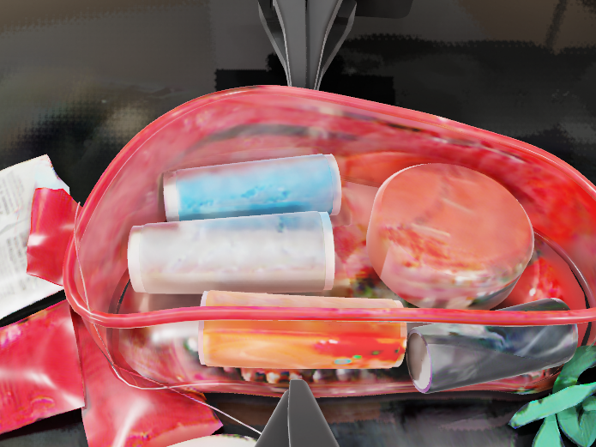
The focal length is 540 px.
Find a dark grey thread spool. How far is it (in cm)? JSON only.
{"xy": [448, 372], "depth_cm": 12.6}
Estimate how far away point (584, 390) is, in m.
0.137
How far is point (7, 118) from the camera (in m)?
0.219
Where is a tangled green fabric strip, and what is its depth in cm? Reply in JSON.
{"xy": [580, 416], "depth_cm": 13.9}
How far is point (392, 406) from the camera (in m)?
0.143
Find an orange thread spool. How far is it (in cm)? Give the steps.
Location: (229, 336)
Endpoints: (198, 342), (405, 348)
Size in the image = √((405 − 198)² + (348 − 342)²) = 207 px
Real size ≈ 5.0 cm
Depth = focal length × real size / size in the image = 540 × 5.0 / 207 = 13.0 cm
